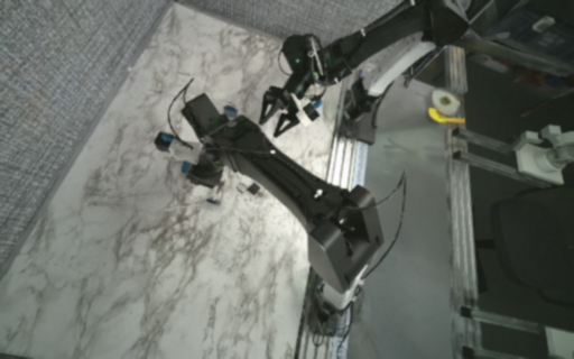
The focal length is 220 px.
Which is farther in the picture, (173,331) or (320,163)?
(320,163)

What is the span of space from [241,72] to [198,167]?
486mm

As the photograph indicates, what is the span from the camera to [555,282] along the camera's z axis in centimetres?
117.1

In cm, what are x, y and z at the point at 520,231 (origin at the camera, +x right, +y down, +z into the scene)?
(128.5, 28.7, 122.3)

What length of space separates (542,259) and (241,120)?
175.0 centimetres

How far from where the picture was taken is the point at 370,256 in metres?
0.30

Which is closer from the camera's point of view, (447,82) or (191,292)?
(191,292)

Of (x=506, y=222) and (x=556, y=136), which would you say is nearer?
(x=556, y=136)

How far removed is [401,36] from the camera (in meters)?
0.49

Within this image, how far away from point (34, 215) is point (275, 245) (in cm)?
61.7

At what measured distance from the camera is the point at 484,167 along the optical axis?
0.91 metres

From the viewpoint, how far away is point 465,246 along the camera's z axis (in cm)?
79.0

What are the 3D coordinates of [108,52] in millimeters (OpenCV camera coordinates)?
(-539, -384, 671)

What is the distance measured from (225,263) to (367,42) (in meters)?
0.65

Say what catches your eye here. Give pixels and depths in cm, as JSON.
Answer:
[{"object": "white reel", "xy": [450, 109], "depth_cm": 93.7}]

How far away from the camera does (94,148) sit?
0.62 meters

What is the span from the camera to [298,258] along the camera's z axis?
65.2 centimetres

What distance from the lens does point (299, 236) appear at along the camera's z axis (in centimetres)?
67.3
